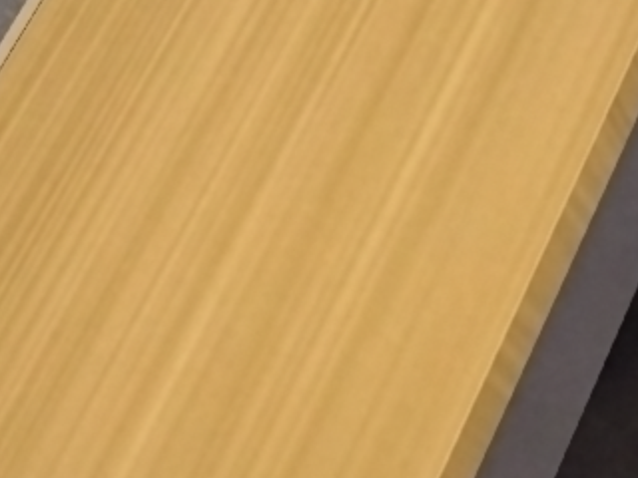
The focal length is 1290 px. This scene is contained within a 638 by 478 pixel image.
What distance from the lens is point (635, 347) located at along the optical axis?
284 mm

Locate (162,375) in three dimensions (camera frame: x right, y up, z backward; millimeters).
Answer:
(-30, -26, -247)

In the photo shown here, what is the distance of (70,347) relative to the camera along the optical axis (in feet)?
0.856

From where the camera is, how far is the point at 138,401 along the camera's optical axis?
0.247 m

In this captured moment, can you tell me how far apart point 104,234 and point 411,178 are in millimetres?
70

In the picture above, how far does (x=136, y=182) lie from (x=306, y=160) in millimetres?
41

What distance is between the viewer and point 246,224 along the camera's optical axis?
254mm

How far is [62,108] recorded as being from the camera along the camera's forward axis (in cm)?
29.5

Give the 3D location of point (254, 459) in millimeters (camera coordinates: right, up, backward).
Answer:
(-11, -39, -229)

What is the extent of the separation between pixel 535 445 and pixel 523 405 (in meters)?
0.012

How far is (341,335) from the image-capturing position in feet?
0.760

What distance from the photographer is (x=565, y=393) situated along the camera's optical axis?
24.4cm

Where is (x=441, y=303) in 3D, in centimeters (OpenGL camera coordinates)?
(2.1, -1.1, -22.5)

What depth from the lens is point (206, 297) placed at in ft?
0.821

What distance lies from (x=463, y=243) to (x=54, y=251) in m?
0.095

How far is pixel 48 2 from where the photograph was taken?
31.5 cm
